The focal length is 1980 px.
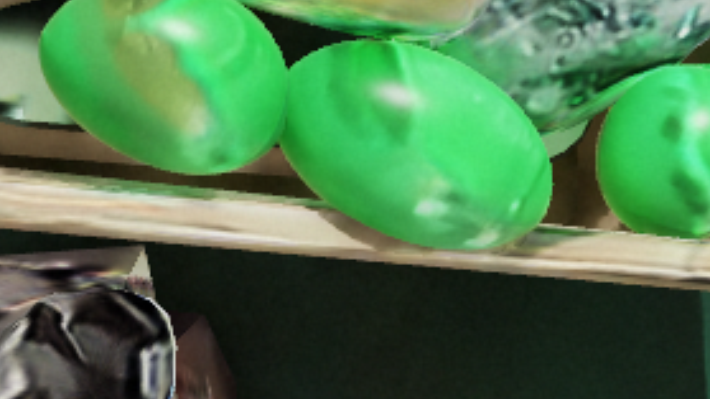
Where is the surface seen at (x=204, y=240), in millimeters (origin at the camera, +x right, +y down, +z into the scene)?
(-34, 9, 451)

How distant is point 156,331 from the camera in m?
0.45

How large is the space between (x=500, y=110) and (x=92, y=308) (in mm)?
103

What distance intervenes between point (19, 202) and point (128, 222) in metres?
0.03

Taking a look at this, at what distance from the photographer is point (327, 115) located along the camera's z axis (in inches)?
17.40

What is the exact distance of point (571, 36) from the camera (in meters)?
0.48

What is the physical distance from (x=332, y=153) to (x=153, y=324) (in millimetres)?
56

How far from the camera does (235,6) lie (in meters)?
0.44

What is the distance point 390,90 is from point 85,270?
82 millimetres

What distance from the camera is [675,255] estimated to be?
0.48 meters

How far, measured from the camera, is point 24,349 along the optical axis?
0.43 metres

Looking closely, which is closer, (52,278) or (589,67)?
(52,278)

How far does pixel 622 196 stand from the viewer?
19.05 inches

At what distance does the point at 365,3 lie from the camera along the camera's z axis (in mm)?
455

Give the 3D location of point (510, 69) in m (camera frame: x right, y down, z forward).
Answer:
(0.037, -0.031, 0.474)
